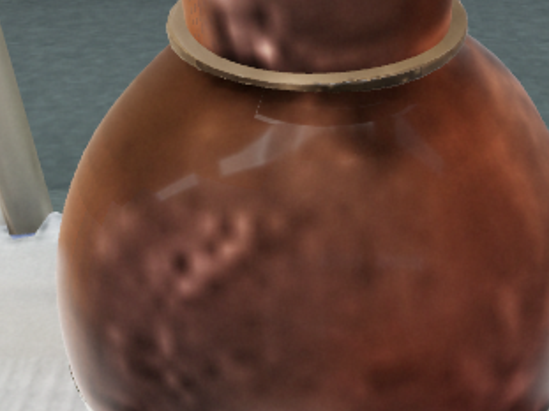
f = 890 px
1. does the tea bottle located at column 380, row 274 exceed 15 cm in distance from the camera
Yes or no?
no
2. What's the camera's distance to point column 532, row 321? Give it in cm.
9.0 cm
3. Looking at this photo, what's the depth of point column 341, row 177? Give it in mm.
83 mm
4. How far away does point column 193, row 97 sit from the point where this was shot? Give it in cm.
9.0 cm
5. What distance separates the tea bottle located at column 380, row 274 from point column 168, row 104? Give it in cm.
2.7 cm
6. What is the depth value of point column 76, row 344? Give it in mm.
99 mm
